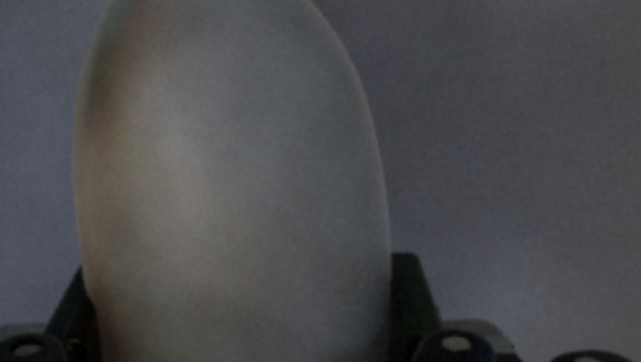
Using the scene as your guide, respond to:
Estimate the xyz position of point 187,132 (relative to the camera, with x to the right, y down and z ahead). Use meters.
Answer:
(-0.019, -0.007, 0.131)

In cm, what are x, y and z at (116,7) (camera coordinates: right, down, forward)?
(-3.2, -2.7, 14.0)

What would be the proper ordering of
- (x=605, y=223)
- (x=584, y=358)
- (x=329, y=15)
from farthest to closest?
(x=605, y=223)
(x=329, y=15)
(x=584, y=358)

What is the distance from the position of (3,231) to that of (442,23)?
0.130 m

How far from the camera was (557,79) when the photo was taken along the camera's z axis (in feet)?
0.754

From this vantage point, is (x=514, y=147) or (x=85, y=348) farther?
(x=514, y=147)

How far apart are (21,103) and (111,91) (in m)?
0.100

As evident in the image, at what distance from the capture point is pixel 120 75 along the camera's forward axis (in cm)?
13.5

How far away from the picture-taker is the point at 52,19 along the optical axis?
0.707 feet

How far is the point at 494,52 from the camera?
22.5 centimetres

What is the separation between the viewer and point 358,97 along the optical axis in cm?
15.1

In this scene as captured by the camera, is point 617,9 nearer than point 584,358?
No

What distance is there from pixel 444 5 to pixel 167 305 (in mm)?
113

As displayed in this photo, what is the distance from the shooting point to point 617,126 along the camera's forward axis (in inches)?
9.33

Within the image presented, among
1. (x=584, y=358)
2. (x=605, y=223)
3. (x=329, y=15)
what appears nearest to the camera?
(x=584, y=358)

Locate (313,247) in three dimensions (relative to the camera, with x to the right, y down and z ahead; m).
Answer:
(-0.001, 0.011, 0.143)

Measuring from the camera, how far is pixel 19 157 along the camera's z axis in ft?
0.763

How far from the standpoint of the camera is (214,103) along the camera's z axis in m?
0.131

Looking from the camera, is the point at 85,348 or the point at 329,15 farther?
the point at 329,15

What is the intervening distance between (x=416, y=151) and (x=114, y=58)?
0.117 metres

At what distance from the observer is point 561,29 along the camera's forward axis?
8.80 inches

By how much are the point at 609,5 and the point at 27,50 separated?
0.142 metres

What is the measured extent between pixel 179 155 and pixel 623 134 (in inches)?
5.74
